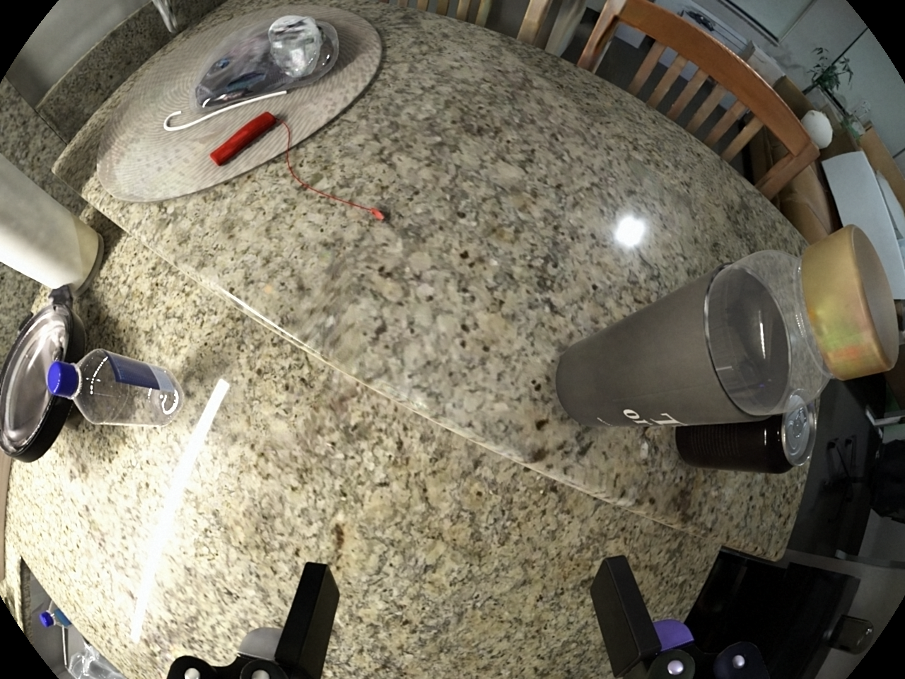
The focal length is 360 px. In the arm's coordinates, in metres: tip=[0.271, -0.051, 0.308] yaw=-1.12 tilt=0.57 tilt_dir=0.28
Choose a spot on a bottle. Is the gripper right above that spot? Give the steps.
Bottle: pixel (628, 372)
Spot straight below the gripper: (430, 464)
Gap right in the image ≈ 0.091 m
Gap up in the image ≈ 0.068 m
Image right, in the arm's axes = (cos(yaw), sin(yaw)) = (cos(-1.12), sin(-1.12)) = (0.436, -0.900)
Image up, in the arm's axes = (-sin(yaw), cos(yaw)) = (0.900, 0.436)
Move = gap right * image right + gap up * image up = 0.091 * (0.436, -0.900) + 0.068 * (0.900, 0.436) = (0.101, -0.052) m
Goal = tip + move = (0.271, -0.051) + (0.101, -0.052) = (0.372, -0.103) m
Length of the move = sqrt(0.101^2 + (-0.052)^2) = 0.114 m
Lined up (within 0.02 m)? 0.114 >= 0.02, so no
